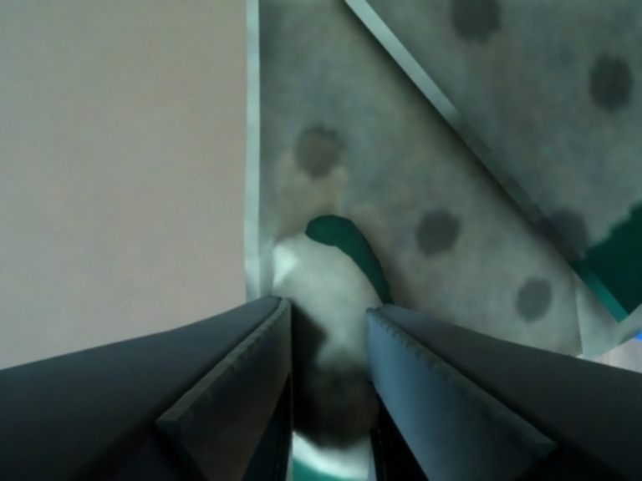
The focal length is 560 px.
[request] Estimate depth: point (197, 207). Report lengths in inches.
[reply] 13.6 inches.
[request] Does point (2, 142) or point (584, 270) sit farther from the camera?
[reply] Point (2, 142).
[request] Tell me the distance from the viewpoint to point (399, 258). Report lengths in inches.
[reply] 3.6 inches.
[request] Which is at less depth: point (386, 226) or point (104, 286)?
[reply] Point (386, 226).
[request] Please report the distance between the lens and point (326, 53). Report lengths in inches.
[reply] 3.2 inches.
